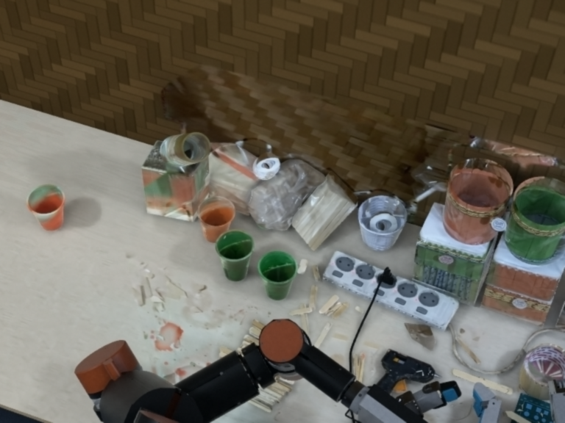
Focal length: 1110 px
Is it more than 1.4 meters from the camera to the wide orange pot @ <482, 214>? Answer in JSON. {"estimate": true}
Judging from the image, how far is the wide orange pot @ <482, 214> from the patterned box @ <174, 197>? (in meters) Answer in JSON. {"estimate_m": 0.60}
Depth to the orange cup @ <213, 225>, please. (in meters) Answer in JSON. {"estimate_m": 2.05}
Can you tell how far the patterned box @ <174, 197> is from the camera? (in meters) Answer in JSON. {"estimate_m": 2.10}
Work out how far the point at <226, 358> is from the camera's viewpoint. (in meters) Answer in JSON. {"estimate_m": 1.67}
